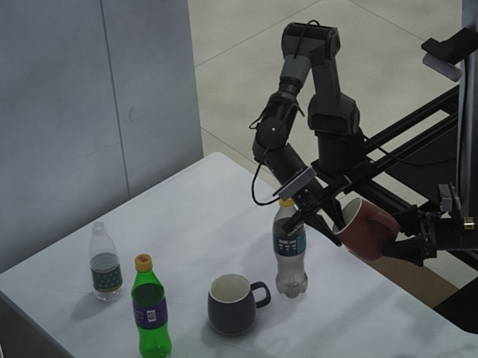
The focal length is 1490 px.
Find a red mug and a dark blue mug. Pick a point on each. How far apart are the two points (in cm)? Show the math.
Red mug: pixel (364, 237), depth ≈ 254.3 cm
Dark blue mug: pixel (230, 301), depth ≈ 275.2 cm
Offset in the image plane ≈ 26.3 cm
Depth offset = 275.2 - 254.3 = 20.9 cm
Total distance = sqrt(offset in the image plane^2 + depth offset^2) = sqrt(26.3^2 + 20.9^2) = 33.6 cm
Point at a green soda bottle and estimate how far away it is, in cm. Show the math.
Location: (157, 317)
Edge pixels: (134, 315), (167, 310)
Span in pixels = sqrt((167 - 134)^2 + (315 - 310)^2) = 33 px
Actual span ≈ 6.1 cm
Distance = focal length * actual span / span in pixels = 1490 * 6.1 / 33 = 275.4 cm
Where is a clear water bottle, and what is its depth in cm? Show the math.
Location: (106, 256)
Edge pixels: (89, 263), (118, 258)
Span in pixels = sqrt((118 - 89)^2 + (263 - 258)^2) = 29 px
Actual span ≈ 5.8 cm
Distance = focal length * actual span / span in pixels = 1490 * 5.8 / 29 = 298.0 cm
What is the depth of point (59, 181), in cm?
301.7
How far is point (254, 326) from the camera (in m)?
2.824
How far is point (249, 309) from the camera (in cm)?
278.0
